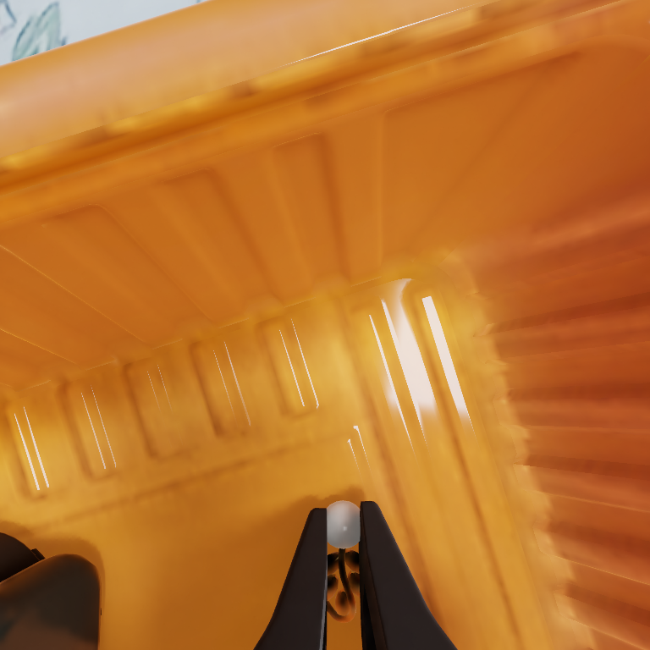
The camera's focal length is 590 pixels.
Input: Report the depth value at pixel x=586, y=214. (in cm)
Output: Its depth is about 9 centimeters.
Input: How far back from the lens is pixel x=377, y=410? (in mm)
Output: Roughly 128 millimeters from the viewpoint.
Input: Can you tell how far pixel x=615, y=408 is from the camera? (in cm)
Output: Roughly 10 centimeters.
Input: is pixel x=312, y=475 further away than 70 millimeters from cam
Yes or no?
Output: Yes
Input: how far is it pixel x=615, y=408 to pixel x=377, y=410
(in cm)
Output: That's roughly 5 centimeters.
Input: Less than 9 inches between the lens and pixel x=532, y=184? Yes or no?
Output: Yes
